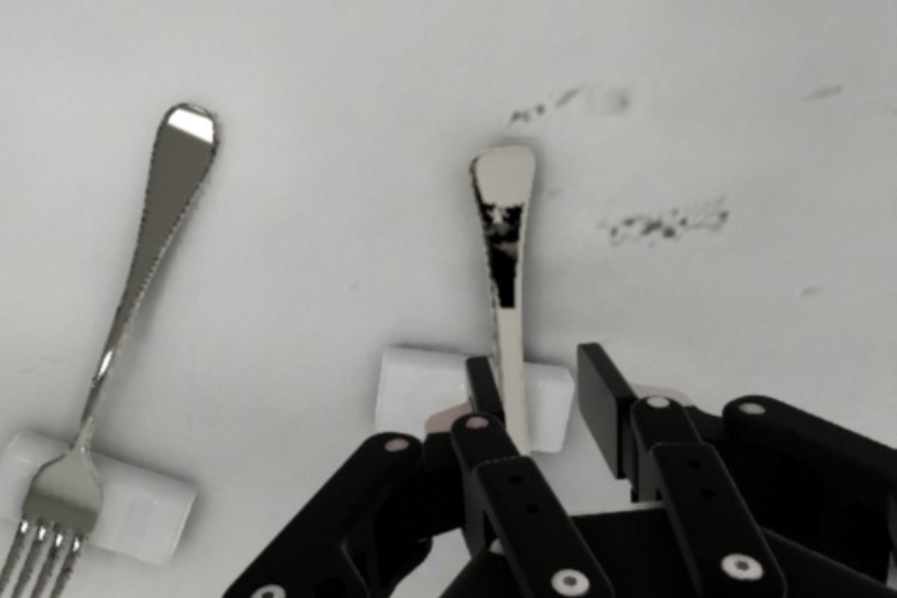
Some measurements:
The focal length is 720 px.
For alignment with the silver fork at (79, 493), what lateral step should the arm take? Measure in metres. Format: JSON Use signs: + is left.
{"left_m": 0.156}
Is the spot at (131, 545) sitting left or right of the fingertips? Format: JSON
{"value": "left"}
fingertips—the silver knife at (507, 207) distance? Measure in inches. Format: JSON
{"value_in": 2.4}
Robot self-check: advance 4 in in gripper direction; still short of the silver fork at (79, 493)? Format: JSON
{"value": false}
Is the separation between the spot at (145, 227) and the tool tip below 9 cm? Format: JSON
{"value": false}
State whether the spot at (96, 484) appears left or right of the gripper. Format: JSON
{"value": "left"}
